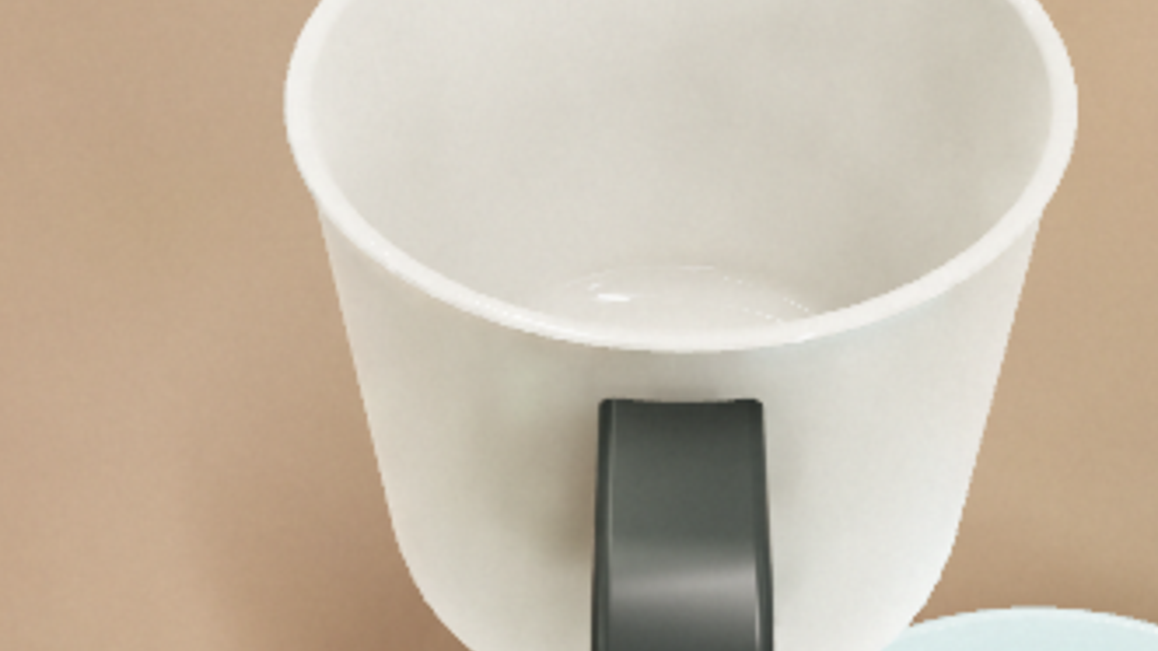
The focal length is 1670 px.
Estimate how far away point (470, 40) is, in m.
0.231
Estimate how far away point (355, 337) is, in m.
0.200
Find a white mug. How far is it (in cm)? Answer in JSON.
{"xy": [697, 292], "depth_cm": 27.4}
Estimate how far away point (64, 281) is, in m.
0.354
